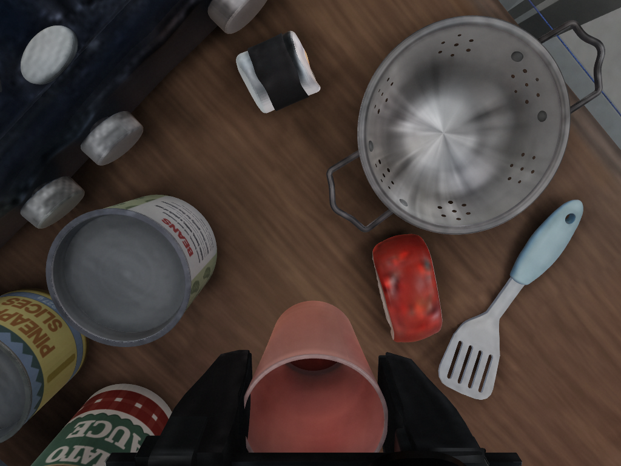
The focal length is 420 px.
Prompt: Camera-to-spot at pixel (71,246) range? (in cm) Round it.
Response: 20 cm

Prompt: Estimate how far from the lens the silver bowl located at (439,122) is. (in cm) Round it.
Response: 22 cm

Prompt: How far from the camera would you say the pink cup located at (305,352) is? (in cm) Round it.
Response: 12 cm

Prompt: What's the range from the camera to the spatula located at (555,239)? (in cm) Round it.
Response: 23 cm

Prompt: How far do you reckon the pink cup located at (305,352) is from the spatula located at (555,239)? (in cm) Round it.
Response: 18 cm

